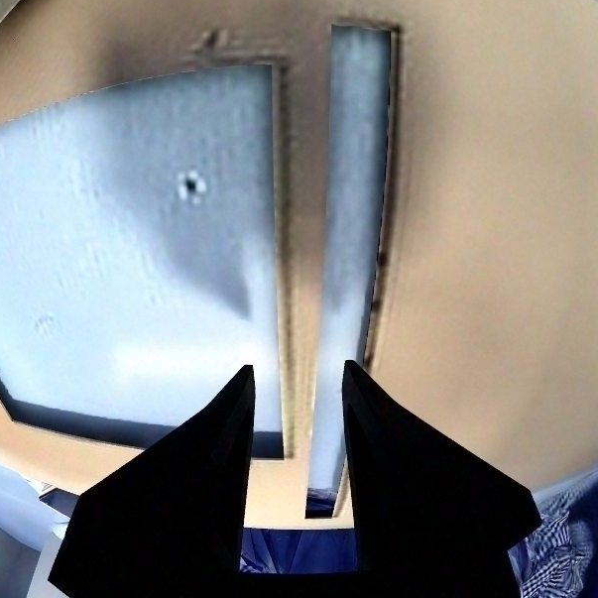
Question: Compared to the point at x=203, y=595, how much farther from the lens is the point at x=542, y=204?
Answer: Estimated 6.7 centimeters.

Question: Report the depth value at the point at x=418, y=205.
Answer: It's 9.9 centimeters away.

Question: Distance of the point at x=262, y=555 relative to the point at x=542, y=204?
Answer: Approximately 29.0 centimeters.

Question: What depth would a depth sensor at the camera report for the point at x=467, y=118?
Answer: It's roughly 8.5 centimeters from the lens.

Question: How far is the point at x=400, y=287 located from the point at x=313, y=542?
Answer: That's roughly 22.1 centimeters.

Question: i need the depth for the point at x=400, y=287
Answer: Looks like 11.3 centimeters.

